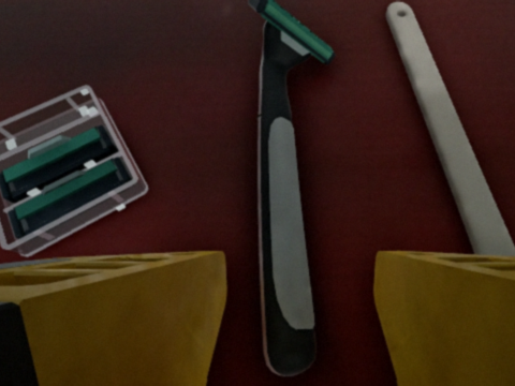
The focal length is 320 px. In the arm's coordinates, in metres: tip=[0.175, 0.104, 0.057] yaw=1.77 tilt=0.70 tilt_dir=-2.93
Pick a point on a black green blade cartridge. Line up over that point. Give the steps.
Black green blade cartridge: at (290, 32)
Going straight down, the gripper lands at: (298, 275)
Gap right in the picture: about -0.003 m
Gap up in the picture: about 0.086 m
Picture right, in the arm's axes = (cos(yaw), sin(yaw)) = (cos(1.77), sin(1.77)) = (-0.198, 0.980)
Picture up, in the arm's axes = (-sin(yaw), cos(yaw)) = (-0.980, -0.198)
Move = gap right * picture right + gap up * picture up = -0.003 * (-0.198, 0.980) + 0.086 * (-0.980, -0.198) = (-0.084, -0.020) m
Target = tip + move = (0.175, 0.104) + (-0.084, -0.020) = (0.091, 0.084) m
Distance to move = sqrt((-0.084)^2 + (-0.020)^2) = 0.086 m
Lined up already (within 0.02 m)? 0.086 >= 0.02, so no
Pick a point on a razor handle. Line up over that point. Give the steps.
Razor handle: at (277, 206)
Going straight down, the gripper lands at: (298, 275)
Gap right in the picture: about -0.007 m
Gap up in the picture: about 0.020 m
Picture right, in the arm's axes = (cos(yaw), sin(yaw)) = (cos(1.77), sin(1.77)) = (-0.198, 0.980)
Picture up, in the arm's axes = (-sin(yaw), cos(yaw)) = (-0.980, -0.198)
Move = gap right * picture right + gap up * picture up = -0.007 * (-0.198, 0.980) + 0.020 * (-0.980, -0.198) = (-0.018, -0.011) m
Target = tip + move = (0.175, 0.104) + (-0.018, -0.011) = (0.157, 0.093) m
Distance to move = sqrt((-0.018)^2 + (-0.011)^2) = 0.021 m
Lined up already (within 0.02 m)? 0.021 >= 0.02, so no
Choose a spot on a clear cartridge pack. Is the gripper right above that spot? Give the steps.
Clear cartridge pack: at (68, 113)
Going straight down, the gripper lands at: (298, 275)
Gap right in the picture: about -0.091 m
Gap up in the picture: about 0.065 m
Picture right, in the arm's axes = (cos(yaw), sin(yaw)) = (cos(1.77), sin(1.77)) = (-0.198, 0.980)
Picture up, in the arm's axes = (-sin(yaw), cos(yaw)) = (-0.980, -0.198)
Move = gap right * picture right + gap up * picture up = -0.091 * (-0.198, 0.980) + 0.065 * (-0.980, -0.198) = (-0.046, -0.102) m
Target = tip + move = (0.175, 0.104) + (-0.046, -0.102) = (0.129, 0.002) m
Distance to move = sqrt((-0.046)^2 + (-0.102)^2) = 0.112 m
Lined up (within 0.02 m)? 0.112 >= 0.02, so no
